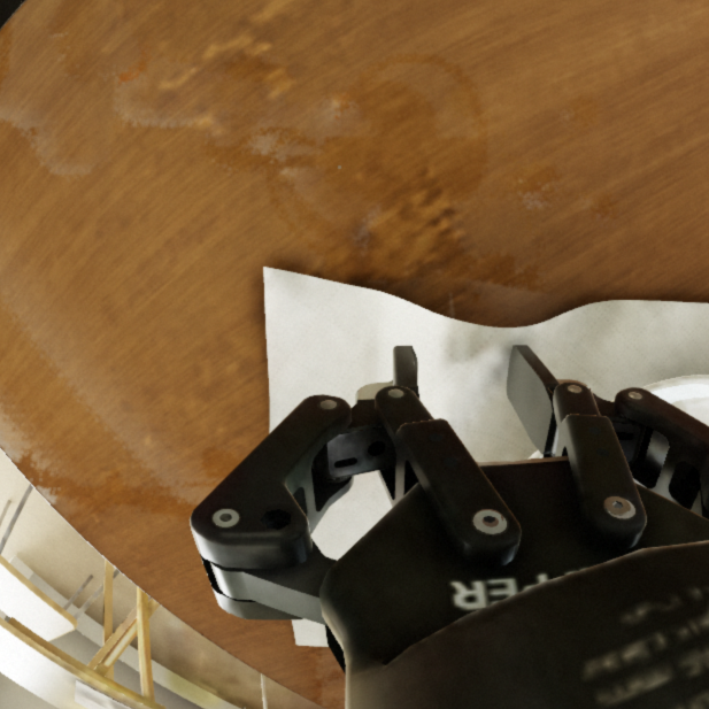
[INFO] the point at [64, 122] camera distance: 6.7 in.
[INFO] depth of the point at [457, 385]: 7.0 in.
[INFO] the table at [46, 681] behind the point at [649, 351] (depth): 19.3 in.
[INFO] sensor-to-point at [47, 353] distance: 8.6 in.
[INFO] the point at [422, 492] distance from viewpoint: 3.6 in.
